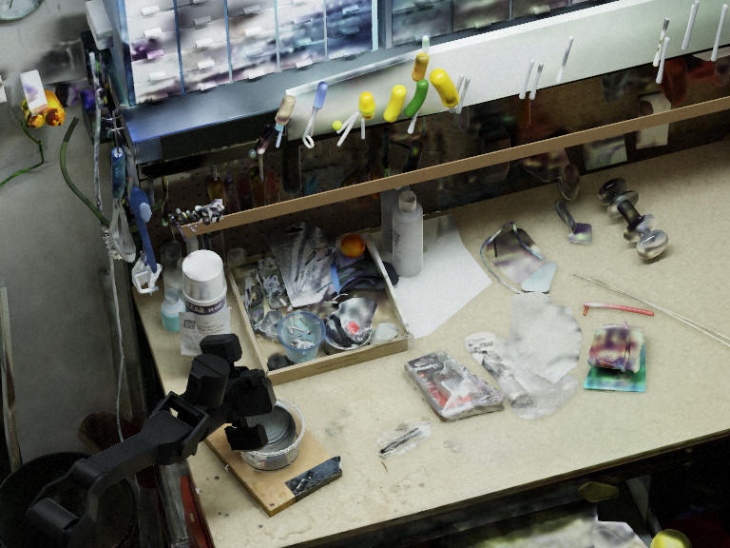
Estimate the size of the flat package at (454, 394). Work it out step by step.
Actual span ≈ 15.1 cm
Edge pixels: (408, 361), (480, 413)
Span in the image = √((480 - 408)² + (413 - 361)²) = 89 px
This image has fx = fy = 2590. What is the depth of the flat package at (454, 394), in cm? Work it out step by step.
Depth = focal length · actual span / span in the image = 2590 · 15.1 / 89 = 439.4 cm
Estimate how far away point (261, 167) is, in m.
4.241
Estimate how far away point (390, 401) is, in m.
4.217
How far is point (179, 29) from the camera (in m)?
3.772
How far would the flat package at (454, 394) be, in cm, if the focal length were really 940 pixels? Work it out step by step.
Depth = focal length · actual span / span in the image = 940 · 15.1 / 89 = 159.5 cm
